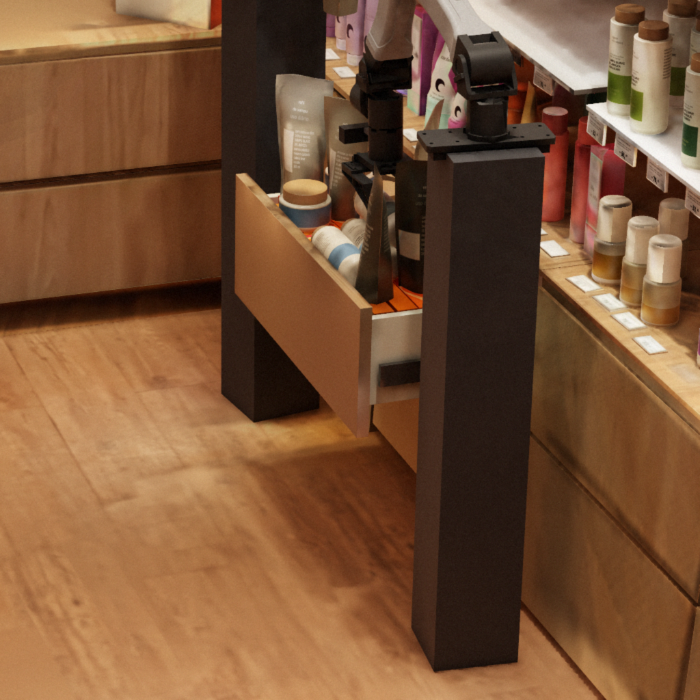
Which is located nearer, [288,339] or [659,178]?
[659,178]

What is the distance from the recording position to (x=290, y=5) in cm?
485.5

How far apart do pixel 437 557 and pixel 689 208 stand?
708 mm

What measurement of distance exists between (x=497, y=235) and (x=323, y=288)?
46.2cm

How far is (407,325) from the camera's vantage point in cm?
437.8

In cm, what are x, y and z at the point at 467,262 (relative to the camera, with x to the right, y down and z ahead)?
(17.6, -13.0, 408.3)

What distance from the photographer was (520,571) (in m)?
4.335

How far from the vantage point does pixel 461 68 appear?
4035mm

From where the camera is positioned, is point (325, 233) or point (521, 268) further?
point (325, 233)

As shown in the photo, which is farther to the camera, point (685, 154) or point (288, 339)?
point (288, 339)

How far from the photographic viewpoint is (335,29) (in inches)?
209.89

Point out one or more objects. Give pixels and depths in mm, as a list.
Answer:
- dark packet (379, 269): 4369 mm
- green patch bottle (644, 119): 4129 mm
- open wooden drawer (309, 294): 4521 mm

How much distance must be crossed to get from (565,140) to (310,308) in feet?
1.647

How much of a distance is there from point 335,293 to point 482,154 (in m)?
0.460

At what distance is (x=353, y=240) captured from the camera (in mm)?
4533

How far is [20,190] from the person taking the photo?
17.658ft

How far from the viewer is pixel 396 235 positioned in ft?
14.546

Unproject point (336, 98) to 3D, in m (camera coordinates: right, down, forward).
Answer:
(-0.023, -0.429, 4.668)
